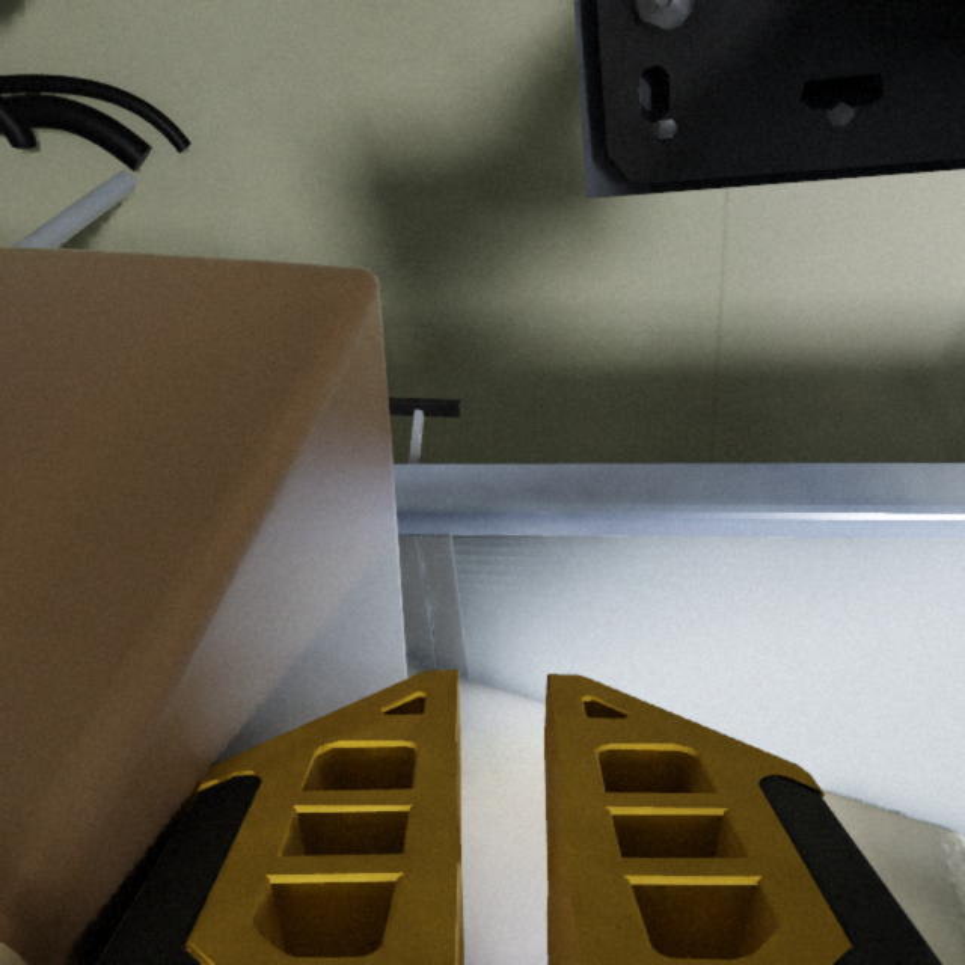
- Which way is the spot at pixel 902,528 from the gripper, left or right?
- right
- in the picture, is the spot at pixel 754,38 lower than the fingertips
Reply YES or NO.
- NO
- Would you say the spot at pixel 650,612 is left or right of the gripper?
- right
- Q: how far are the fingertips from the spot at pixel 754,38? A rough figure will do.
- about 13 centimeters
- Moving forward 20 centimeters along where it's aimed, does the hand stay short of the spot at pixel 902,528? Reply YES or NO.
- NO
